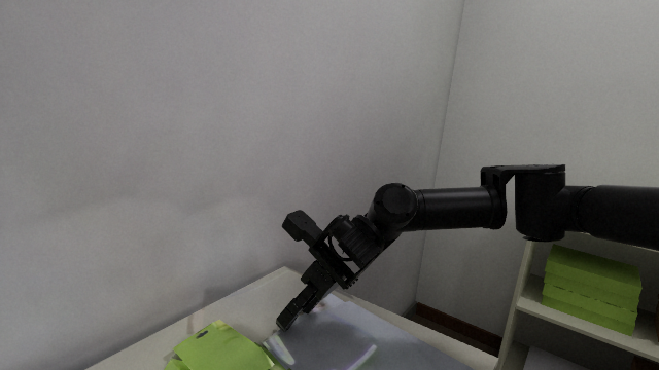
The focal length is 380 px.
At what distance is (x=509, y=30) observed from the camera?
1701 millimetres

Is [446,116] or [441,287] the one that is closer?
[446,116]

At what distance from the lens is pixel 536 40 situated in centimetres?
164.6

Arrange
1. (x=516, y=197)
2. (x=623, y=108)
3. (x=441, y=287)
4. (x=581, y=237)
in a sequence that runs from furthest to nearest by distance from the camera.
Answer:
(x=441, y=287), (x=581, y=237), (x=623, y=108), (x=516, y=197)

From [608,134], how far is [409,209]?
1.407 metres

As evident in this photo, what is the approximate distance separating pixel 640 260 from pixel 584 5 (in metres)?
1.081

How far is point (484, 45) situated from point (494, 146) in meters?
0.479

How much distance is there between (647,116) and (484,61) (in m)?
0.678

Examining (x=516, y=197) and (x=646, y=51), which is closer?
(x=516, y=197)

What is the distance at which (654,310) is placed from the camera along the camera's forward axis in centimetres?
157.0

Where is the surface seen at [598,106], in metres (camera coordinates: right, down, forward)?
(1.118, -0.327, 1.560)

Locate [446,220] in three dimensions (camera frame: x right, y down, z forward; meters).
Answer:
(0.203, 0.062, 0.652)

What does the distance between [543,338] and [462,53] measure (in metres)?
1.454

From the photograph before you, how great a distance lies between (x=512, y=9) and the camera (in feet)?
5.513

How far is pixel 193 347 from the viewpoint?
2.163 ft

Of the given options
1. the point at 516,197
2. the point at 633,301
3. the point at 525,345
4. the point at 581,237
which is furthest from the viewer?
the point at 525,345

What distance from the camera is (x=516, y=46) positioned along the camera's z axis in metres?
1.696

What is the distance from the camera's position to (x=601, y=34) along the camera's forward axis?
4.965 ft

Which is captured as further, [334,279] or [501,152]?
[501,152]

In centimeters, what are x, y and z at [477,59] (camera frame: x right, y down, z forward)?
(70.8, -60.5, 180.1)

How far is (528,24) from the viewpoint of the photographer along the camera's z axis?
1.653 m

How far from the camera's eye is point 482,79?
1803 mm

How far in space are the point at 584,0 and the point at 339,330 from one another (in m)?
1.648
